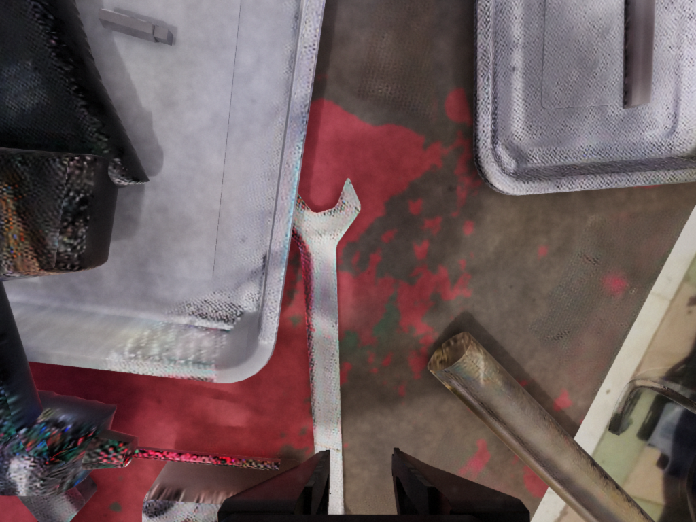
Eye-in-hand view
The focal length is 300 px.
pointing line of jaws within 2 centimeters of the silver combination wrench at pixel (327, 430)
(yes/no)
No.
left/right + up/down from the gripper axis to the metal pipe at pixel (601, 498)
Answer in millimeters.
196 to the right / 86 down
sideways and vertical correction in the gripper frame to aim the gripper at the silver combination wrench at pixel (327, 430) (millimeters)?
23 to the left / 33 down
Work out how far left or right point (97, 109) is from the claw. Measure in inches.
6.0 to the left
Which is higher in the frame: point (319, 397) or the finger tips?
Point (319, 397).
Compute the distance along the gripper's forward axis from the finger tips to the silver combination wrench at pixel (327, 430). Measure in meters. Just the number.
0.092
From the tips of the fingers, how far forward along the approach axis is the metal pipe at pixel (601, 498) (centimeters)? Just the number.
9.0
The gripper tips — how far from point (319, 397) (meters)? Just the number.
0.091
